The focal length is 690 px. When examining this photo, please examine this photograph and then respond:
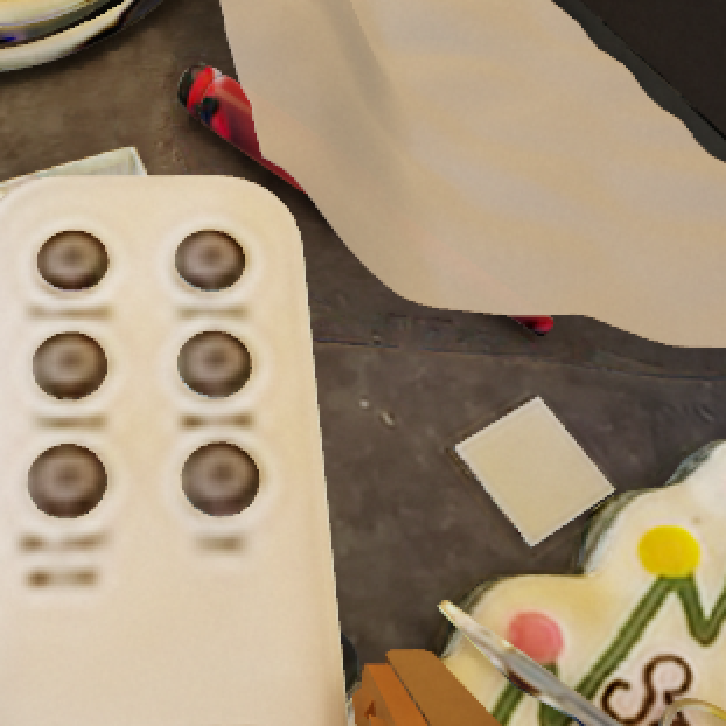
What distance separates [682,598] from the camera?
204 millimetres

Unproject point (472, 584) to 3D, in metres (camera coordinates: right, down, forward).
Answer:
(0.029, 0.066, 0.203)

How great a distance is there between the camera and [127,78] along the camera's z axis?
0.26 metres

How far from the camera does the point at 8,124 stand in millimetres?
242

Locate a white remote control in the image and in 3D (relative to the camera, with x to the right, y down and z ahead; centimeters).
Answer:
[117, 479], at (-2.4, 1.2, 6.5)

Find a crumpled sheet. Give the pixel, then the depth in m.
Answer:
(327,17), 0.211 m

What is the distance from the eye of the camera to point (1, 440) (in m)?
0.06

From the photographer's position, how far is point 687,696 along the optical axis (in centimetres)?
19.2

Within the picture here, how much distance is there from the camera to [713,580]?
21.0 centimetres

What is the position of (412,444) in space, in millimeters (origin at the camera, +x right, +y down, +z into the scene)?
(12, 28, 220)

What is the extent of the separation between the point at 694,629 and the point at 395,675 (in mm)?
171

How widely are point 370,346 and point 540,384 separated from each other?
2.12 inches

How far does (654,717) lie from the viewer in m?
0.19

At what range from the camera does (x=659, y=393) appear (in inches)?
9.91

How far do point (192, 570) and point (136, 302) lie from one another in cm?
3.1
